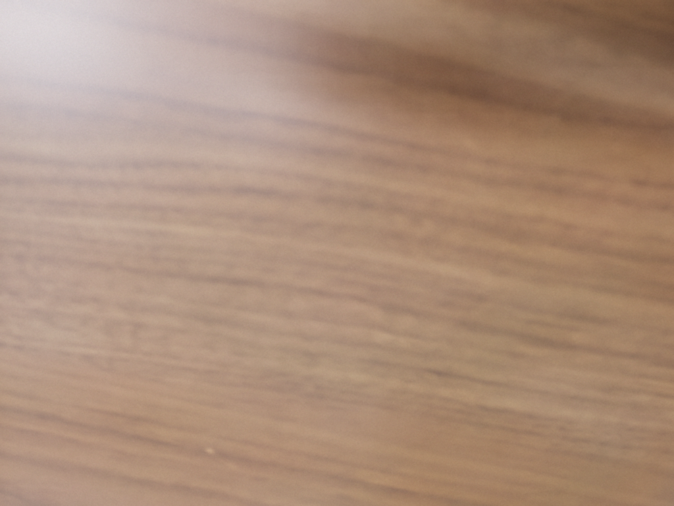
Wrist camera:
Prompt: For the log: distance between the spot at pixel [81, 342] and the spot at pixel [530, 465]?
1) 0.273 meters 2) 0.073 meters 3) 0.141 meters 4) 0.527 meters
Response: 3) 0.141 meters

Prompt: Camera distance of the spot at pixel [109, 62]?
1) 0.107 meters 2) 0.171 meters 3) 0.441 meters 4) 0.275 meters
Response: 2) 0.171 meters

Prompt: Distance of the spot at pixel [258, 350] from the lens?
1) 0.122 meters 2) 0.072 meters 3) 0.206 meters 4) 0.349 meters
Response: 3) 0.206 meters

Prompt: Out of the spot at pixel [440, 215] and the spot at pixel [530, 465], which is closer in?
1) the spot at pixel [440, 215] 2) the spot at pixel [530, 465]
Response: 1) the spot at pixel [440, 215]

